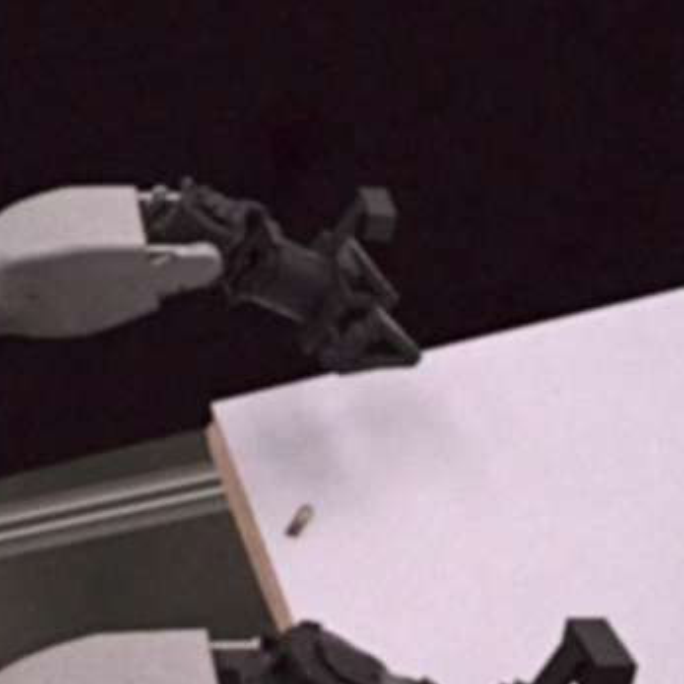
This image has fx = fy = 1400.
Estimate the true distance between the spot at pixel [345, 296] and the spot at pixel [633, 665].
51.5 centimetres
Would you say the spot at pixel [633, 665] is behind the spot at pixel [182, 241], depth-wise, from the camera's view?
No
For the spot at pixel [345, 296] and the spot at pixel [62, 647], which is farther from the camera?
The spot at pixel [345, 296]
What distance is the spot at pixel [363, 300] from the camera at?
129.0 centimetres
